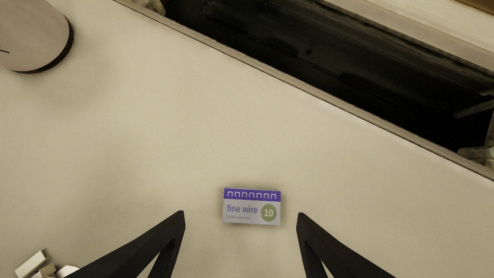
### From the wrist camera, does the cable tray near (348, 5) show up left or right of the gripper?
right

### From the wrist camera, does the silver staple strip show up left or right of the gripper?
left

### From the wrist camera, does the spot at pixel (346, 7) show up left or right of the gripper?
right

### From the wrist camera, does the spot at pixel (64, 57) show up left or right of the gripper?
left

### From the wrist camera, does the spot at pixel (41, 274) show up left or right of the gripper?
left

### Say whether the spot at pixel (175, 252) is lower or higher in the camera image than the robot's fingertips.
lower

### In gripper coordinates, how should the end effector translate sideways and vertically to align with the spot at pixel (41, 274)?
16.6 cm left and 6.8 cm down

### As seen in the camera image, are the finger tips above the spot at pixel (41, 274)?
yes

